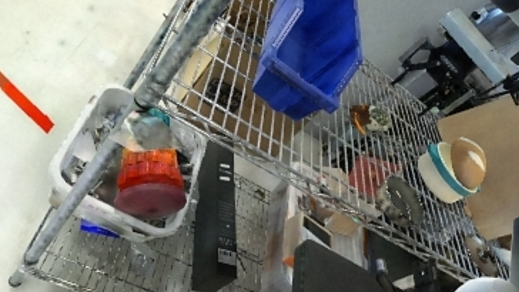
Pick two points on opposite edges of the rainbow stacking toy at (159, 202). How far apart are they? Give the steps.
True size ~ 15.2 cm
Edge pixels: (114, 202), (186, 202)
Apparent size = 186 - 114 = 72 px
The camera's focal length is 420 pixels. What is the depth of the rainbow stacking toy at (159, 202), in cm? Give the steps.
Depth = focal length * true size / apparent size = 420 * 15.2 / 72 = 88.7 cm
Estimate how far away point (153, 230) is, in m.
0.932
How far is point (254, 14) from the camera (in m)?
1.624
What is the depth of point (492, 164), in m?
0.993
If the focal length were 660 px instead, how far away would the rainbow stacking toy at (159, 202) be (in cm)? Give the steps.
Depth = focal length * true size / apparent size = 660 * 15.2 / 72 = 139.3 cm
